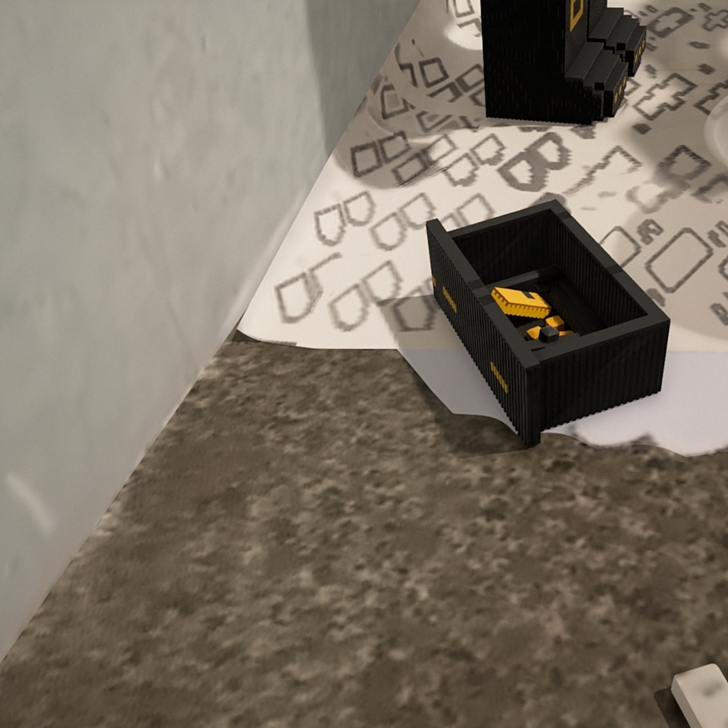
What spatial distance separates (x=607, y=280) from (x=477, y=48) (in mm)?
381

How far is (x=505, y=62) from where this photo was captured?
565 mm

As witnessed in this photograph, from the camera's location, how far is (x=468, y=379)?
406 mm

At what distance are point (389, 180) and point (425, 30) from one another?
0.629 ft

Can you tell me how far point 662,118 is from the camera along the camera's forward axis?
561 mm

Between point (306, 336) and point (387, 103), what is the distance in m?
0.242

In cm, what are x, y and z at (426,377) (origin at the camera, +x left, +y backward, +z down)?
(-3.1, -41.2, 0.7)

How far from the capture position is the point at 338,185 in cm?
54.0

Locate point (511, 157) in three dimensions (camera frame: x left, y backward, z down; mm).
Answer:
(-100, -554, -141)

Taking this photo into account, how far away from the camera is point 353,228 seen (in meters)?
0.519

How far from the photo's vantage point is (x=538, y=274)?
0.427 metres

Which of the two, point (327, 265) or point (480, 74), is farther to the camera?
point (480, 74)

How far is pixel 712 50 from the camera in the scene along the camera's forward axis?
0.624m

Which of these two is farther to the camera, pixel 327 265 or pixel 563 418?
pixel 327 265

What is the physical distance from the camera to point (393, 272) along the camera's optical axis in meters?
0.479

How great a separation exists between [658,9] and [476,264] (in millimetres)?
405

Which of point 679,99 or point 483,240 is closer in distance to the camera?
point 483,240

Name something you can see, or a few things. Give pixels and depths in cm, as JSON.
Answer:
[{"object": "black box", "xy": [624, 376], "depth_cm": 36.7}, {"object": "yellow block", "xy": [516, 300], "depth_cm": 40.6}]
